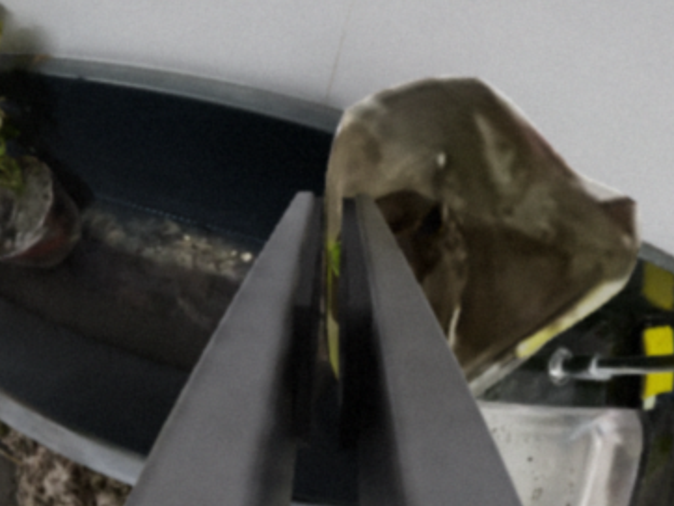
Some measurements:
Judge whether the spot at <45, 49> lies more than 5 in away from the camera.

Yep

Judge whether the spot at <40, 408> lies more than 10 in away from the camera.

Nope

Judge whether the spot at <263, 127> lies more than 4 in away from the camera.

Yep

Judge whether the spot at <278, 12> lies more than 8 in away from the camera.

Nope

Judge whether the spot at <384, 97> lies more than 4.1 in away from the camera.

Nope

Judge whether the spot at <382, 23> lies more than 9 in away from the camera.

Nope

